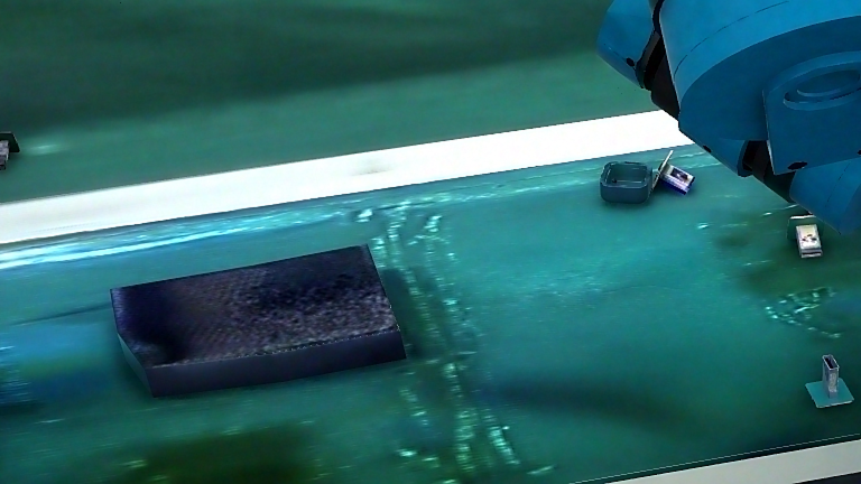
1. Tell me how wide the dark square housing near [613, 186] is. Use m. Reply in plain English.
Measured across, the dark square housing near [613, 186] comes to 0.03 m.
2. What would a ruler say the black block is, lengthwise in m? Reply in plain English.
A ruler laid along the black block would read about 0.16 m.
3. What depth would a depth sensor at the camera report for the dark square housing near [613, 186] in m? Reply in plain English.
The distance from the camera to the dark square housing near [613, 186] is 1.58 m.
